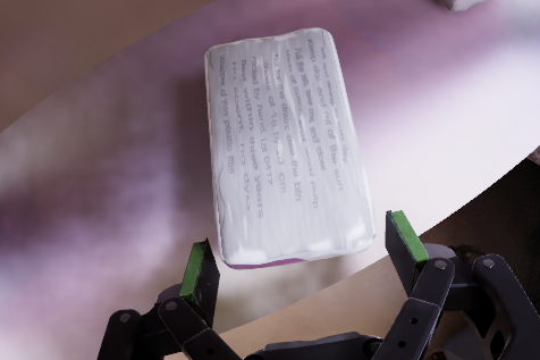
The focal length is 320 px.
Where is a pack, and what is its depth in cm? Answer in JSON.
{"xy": [298, 183], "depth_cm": 11.6}
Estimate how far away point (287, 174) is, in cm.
11.7
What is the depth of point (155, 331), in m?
0.098
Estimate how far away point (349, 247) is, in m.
0.107
